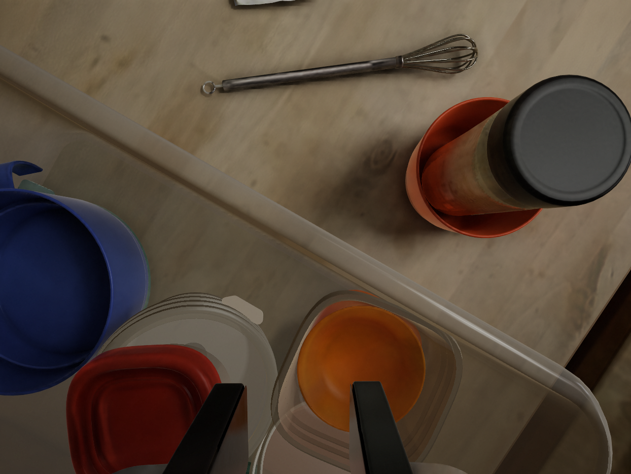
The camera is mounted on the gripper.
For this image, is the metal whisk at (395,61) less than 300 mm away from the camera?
yep
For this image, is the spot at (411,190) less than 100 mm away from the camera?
nope
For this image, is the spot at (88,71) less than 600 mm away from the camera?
yep
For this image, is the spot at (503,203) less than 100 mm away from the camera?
nope
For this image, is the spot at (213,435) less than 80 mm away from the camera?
yep
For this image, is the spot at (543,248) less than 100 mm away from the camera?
nope
